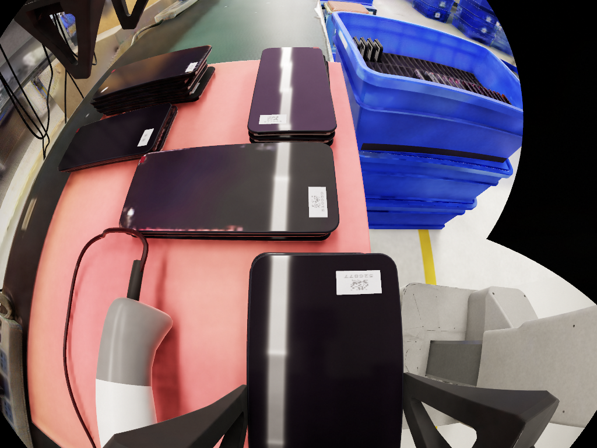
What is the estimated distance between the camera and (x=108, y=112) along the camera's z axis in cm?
24.0

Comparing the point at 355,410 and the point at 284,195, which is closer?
the point at 355,410

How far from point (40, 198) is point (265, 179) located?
45.7 cm

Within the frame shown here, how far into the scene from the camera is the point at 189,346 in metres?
0.14

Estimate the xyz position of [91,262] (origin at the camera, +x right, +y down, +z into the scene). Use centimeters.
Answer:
(-19.0, 3.6, 16.4)

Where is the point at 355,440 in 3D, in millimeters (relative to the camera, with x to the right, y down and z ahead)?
(28, 104, 82)

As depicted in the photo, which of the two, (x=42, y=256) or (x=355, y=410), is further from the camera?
(x=42, y=256)

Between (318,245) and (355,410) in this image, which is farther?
(318,245)

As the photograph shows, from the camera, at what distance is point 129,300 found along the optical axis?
11.1cm

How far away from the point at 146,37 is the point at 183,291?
83.6 centimetres

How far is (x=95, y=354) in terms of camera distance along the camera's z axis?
0.13 metres

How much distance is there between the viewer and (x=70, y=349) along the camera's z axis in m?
0.13

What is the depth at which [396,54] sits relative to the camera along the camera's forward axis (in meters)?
0.63

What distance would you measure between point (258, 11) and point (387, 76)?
0.50 metres

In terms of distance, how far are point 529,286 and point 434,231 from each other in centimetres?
77.2

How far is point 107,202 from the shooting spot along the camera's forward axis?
19.0 cm

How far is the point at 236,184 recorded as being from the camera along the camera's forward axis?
0.17 meters

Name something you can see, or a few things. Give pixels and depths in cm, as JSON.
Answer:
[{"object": "black phone", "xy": [339, 342], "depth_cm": 10.4}, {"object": "stacked blue crates", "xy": [436, 192], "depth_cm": 77.1}]
